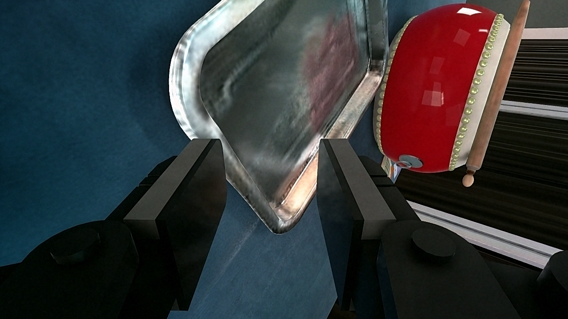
how much farther is the red drum located at x=459, y=51 compared to the point at x=246, y=212
Report lengths in centimeters. Leave out the unit.
Answer:
8.6
I want to know how far the point at x=190, y=151 is from the red drum located at x=459, y=51. Report lengths in centimeters. Leave out the unit.
Answer:
33.5
how far away is the point at x=190, y=151 from the camera in this shot
Report lengths in centimeters. Leave out the unit.
Answer:
6.4
The point at x=3, y=224 and the point at x=344, y=228: distance? Report lengths in centimeters. Leave out the unit.
Answer:
12.2
